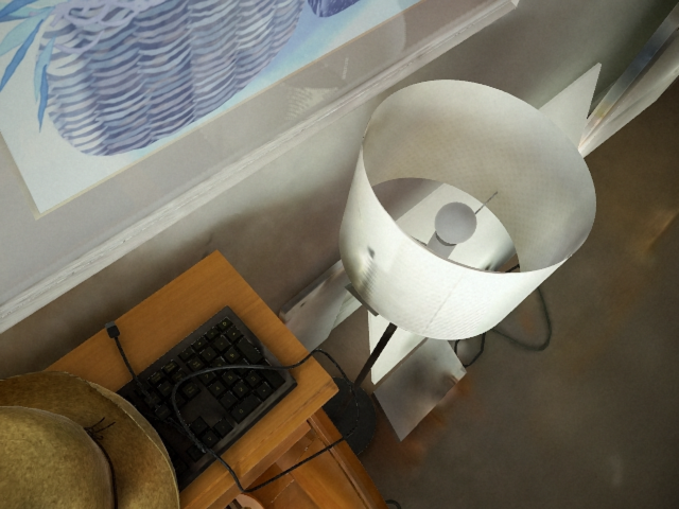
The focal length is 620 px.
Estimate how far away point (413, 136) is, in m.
0.987
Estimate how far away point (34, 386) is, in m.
0.675
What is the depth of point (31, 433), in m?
0.548
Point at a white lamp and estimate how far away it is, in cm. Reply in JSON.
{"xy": [506, 148], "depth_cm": 97.9}
